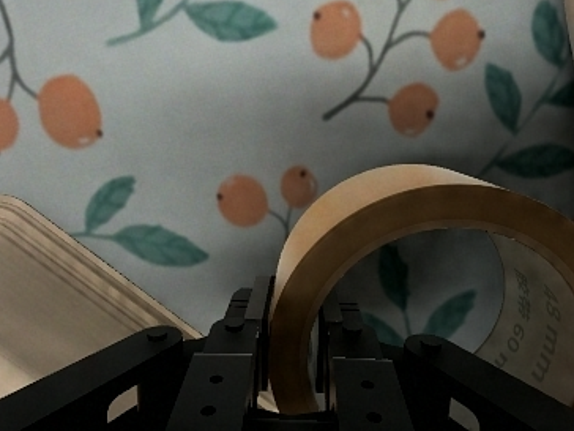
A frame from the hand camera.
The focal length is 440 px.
(1) Depth estimate for pixel column 383, row 292, please. Reply in plain English.
Solution: The camera is separated from pixel column 383, row 292 by 19.3 cm.
(2) Does pixel column 519, row 256 lie farther from the camera than pixel column 573, row 101?
Solution: no
(3) Give the depth of pixel column 197, row 22 relative to the camera. Reply in plain English.
Solution: Relative to the camera, pixel column 197, row 22 sits at a depth of 17.1 cm.
(4) How far off is pixel column 208, row 191 from whoever took this picture? Reply in plain English.
Solution: Seen from the camera, pixel column 208, row 191 lies at a depth of 18.5 cm.
